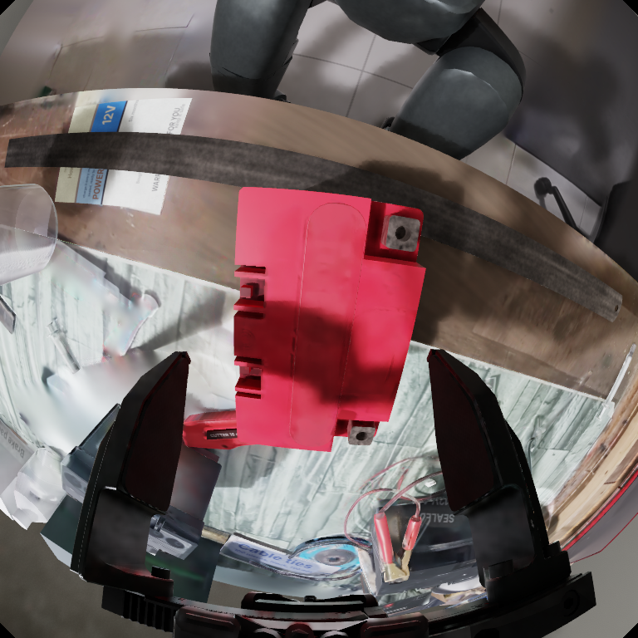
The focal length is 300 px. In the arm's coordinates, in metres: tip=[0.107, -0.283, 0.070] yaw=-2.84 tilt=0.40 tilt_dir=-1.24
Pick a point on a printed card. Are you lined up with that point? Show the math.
Printed card: at (113, 193)
Going straight down, the gripper lands at: (312, 337)
Gap right in the picture ≈ -0.149 m
Gap up in the picture ≈ 0.074 m
Picture right, in the arm's axes = (cos(yaw), sin(yaw)) = (cos(-2.84), sin(-2.84)) = (-0.955, -0.297)
Picture up, in the arm's axes = (-sin(yaw), cos(yaw)) = (0.297, -0.955)
Move = gap right × picture right + gap up × picture up = -0.149 × (-0.955, -0.297) + 0.074 × (0.297, -0.955) = (0.164, -0.026) m
New position = tip + move = (0.107, -0.283) + (0.164, -0.026) = (0.271, -0.309) m
Length of the move = √(0.164² + (-0.026)²) = 0.166 m
Lined up (within 0.02 m)? 0.166 ≥ 0.02, so no
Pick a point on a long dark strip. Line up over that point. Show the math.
Long dark strip: at (140, 148)
Going straight down, the gripper lands at: (312, 337)
Gap right in the picture ≈ -0.122 m
Gap up in the picture ≈ 0.103 m
Picture right, in the arm's axes = (cos(yaw), sin(yaw)) = (cos(-2.84), sin(-2.84)) = (-0.955, -0.297)
Picture up, in the arm's axes = (-sin(yaw), cos(yaw)) = (0.297, -0.955)
Move = gap right × picture right + gap up × picture up = -0.122 × (-0.955, -0.297) + 0.103 × (0.297, -0.955) = (0.147, -0.062) m
New position = tip + move = (0.107, -0.283) + (0.147, -0.062) = (0.254, -0.345) m
Length of the move = √(0.147² + (-0.062)²) = 0.160 m
Lined up already (within 0.02 m)? 0.160 ≥ 0.02, so no
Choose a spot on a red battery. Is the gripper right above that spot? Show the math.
Red battery: at (264, 326)
Going straight down, the gripper lands at: (312, 337)
Gap right in the picture ≈ -0.018 m
Gap up in the picture ≈ 0.005 m
Picture right, in the arm's axes = (cos(yaw), sin(yaw)) = (cos(-2.84), sin(-2.84)) = (-0.955, -0.297)
Picture up, in the arm's axes = (-sin(yaw), cos(yaw)) = (0.297, -0.955)
Move = gap right × picture right + gap up × picture up = -0.018 × (-0.955, -0.297) + 0.005 × (0.297, -0.955) = (0.019, 0.001) m
New position = tip + move = (0.107, -0.283) + (0.019, 0.001) = (0.126, -0.282) m
Length of the move = √(0.019² + 0.001²) = 0.019 m
Lined up (within 0.02 m)? 0.019 < 0.02, so yes
